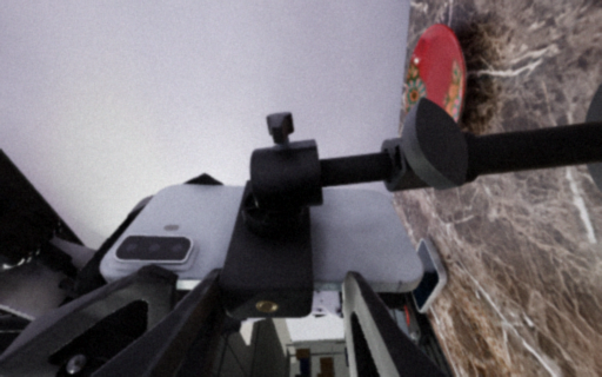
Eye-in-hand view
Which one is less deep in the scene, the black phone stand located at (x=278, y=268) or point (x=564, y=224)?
The black phone stand located at (x=278, y=268).

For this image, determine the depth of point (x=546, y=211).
19 cm.

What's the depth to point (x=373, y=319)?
7 cm.

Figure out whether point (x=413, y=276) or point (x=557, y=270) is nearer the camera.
Point (x=413, y=276).

